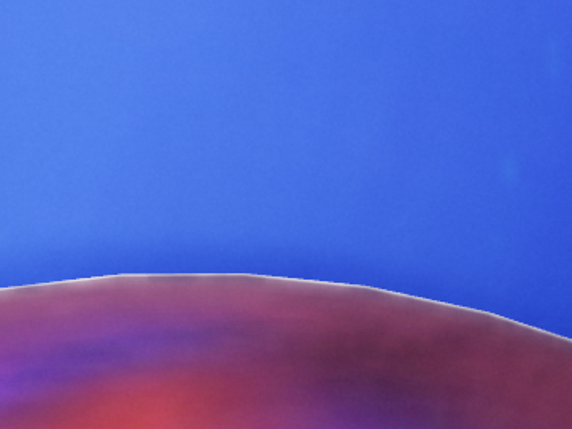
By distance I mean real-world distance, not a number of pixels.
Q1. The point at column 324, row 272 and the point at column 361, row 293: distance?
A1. ~0.05m

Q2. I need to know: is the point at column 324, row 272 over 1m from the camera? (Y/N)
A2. N

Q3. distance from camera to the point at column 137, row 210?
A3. ~0.42m

